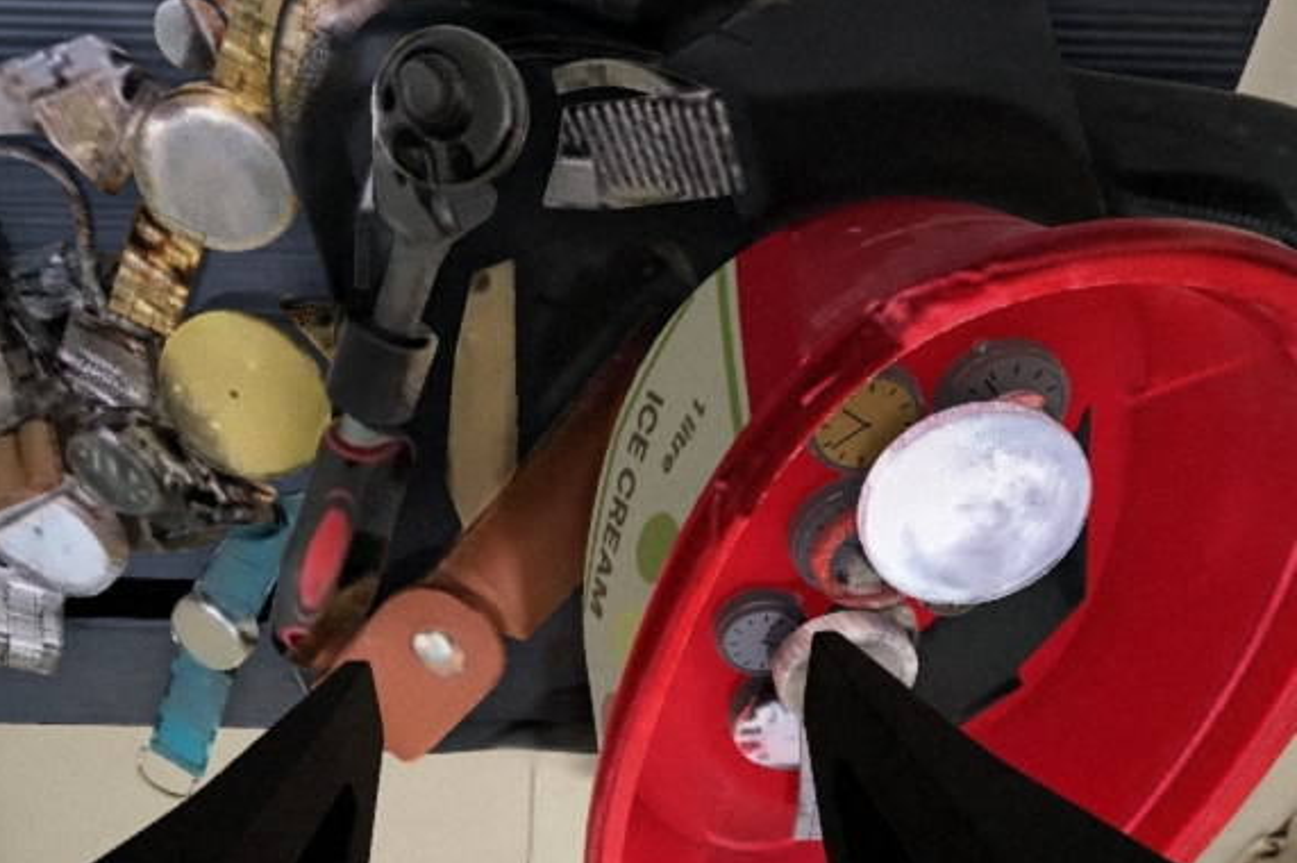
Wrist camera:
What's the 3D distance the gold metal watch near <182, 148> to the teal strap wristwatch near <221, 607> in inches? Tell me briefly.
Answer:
Straight line: 4.7 in.
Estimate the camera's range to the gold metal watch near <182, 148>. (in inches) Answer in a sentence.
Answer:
The gold metal watch near <182, 148> sits about 7.1 in away.
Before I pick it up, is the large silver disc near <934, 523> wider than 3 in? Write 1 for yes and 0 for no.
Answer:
0
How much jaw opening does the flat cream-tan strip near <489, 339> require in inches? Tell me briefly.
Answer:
The flat cream-tan strip near <489, 339>: about 0.6 in.
